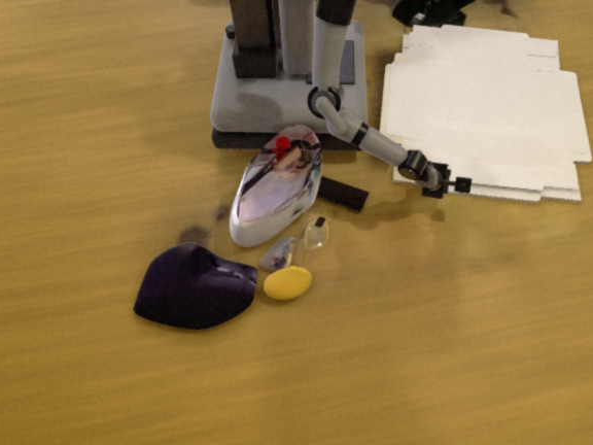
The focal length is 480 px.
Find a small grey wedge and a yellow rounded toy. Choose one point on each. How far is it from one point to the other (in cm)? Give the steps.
Small grey wedge: pixel (277, 259), depth: about 135.9 cm
Yellow rounded toy: pixel (277, 284), depth: about 129.0 cm
Gap in the image plane: about 6.3 cm
Depth gap = 135.9 - 129.0 = 6.9 cm
Total distance = sqrt(gap in the image plane^2 + depth gap^2) = sqrt(6.3^2 + 6.9^2) = 9.3 cm
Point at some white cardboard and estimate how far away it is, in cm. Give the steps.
Position in the image: (513, 101)
Opposite edges: (390, 88), (580, 108)
Size in the image = sqrt((580 - 390)^2 + (108 - 88)^2) = 191 px
Actual size: about 65.2 cm
Distance from the camera = focal length * actual size / size in the image = 480 * 65.2 / 191 = 163.9 cm
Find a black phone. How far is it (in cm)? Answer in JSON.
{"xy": [356, 200], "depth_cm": 148.6}
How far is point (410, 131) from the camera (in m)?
1.619
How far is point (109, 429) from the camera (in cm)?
116.7
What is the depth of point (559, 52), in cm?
183.0
